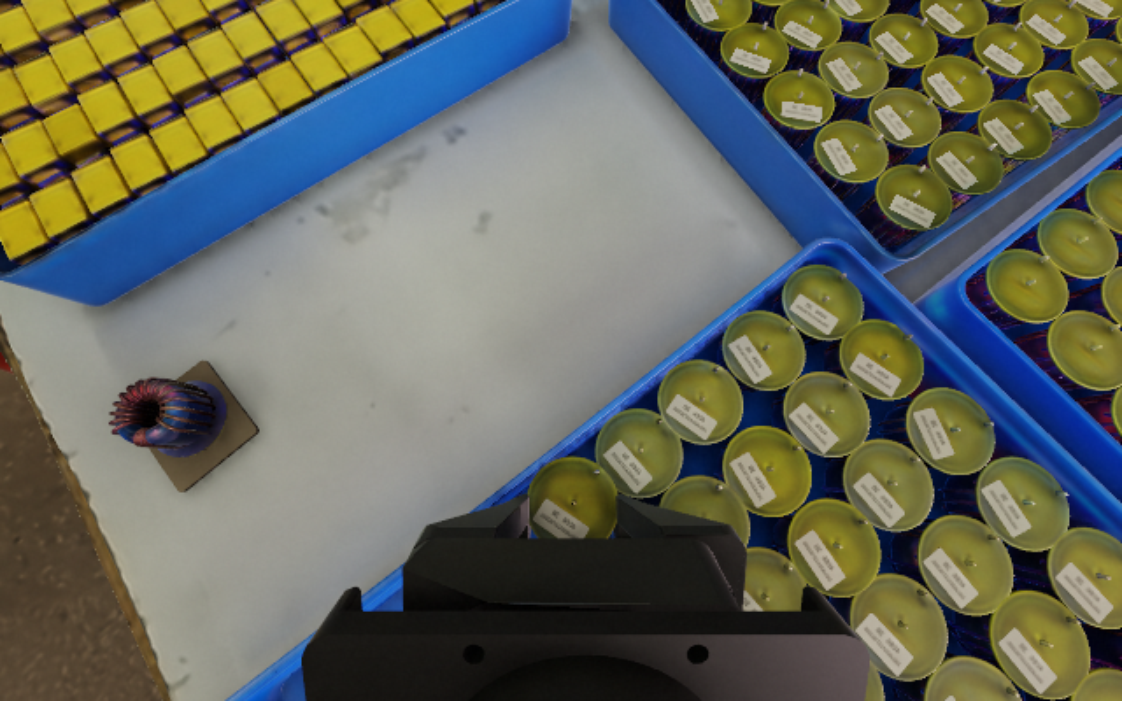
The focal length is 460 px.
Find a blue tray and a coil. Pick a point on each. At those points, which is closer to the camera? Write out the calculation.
Blue tray: at (269, 163), depth ≈ 22.7 cm
Coil: at (582, 505), depth ≈ 17.7 cm
Compare the depths: 17.7 < 22.7
Closer: coil
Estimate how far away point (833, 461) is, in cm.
20.4
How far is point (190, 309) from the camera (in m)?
0.236
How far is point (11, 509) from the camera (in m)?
0.897
